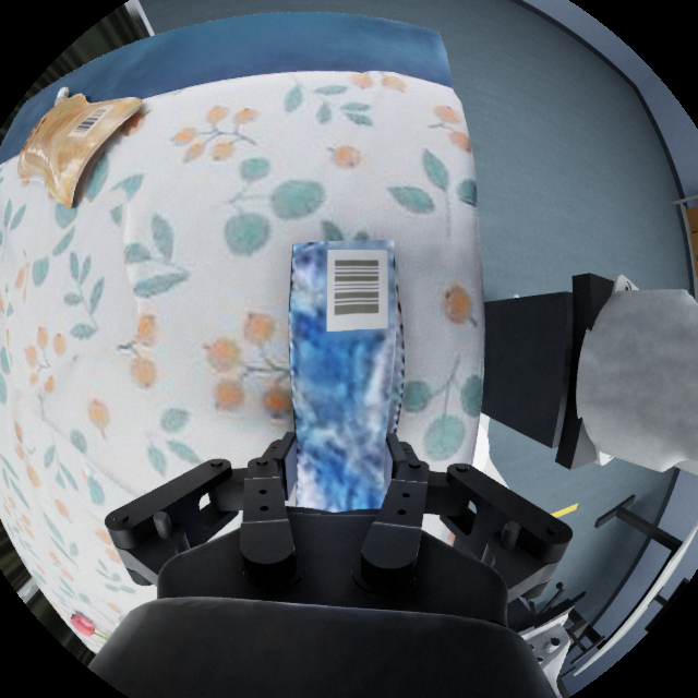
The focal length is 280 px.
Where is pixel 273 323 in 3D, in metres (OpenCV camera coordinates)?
(-0.045, -0.015, 0.163)

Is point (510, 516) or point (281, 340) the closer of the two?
point (510, 516)

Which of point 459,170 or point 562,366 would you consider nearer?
point 459,170

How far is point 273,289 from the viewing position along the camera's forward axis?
0.531 ft

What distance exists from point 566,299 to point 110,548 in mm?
479

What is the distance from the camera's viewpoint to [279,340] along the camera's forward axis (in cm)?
16.4

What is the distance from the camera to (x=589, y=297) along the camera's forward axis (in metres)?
0.17

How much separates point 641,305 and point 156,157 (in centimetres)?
39.1

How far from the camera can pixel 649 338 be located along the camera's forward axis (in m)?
0.12

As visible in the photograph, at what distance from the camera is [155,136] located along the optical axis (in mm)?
140

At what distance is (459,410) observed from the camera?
0.597ft

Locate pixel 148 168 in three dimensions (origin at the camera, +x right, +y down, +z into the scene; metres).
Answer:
(-0.148, -0.133, 0.143)

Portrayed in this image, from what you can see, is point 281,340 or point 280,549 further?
point 281,340

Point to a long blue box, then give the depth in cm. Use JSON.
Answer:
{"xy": [350, 331], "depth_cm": 13.2}

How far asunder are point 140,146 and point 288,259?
0.17 meters

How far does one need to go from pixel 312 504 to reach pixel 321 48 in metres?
0.35

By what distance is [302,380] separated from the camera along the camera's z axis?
0.13 m

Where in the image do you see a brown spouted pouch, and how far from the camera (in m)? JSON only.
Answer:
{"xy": [64, 199], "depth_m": 0.126}

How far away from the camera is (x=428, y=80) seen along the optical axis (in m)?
0.16
